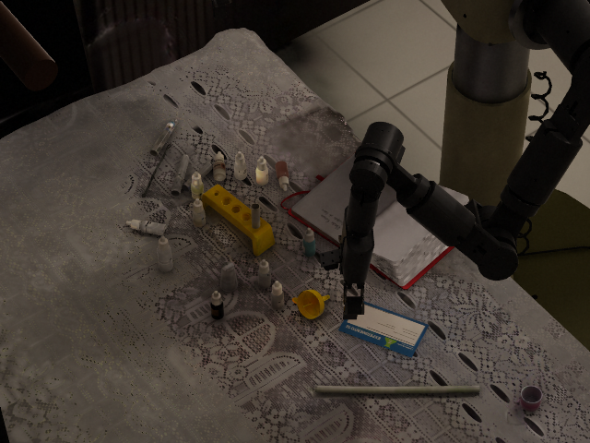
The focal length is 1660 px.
Compute the depth of the blue white card at [402, 328] in camera coordinates. Roughly is fine.
Close to 10 feet.

Say the depth of the small pink cup at [529, 393]. Roughly is fine.
Around 9 feet.

Depth reading at the yellow test tube rack at [218, 198]? Roughly is fine.
Its depth is about 10 feet.

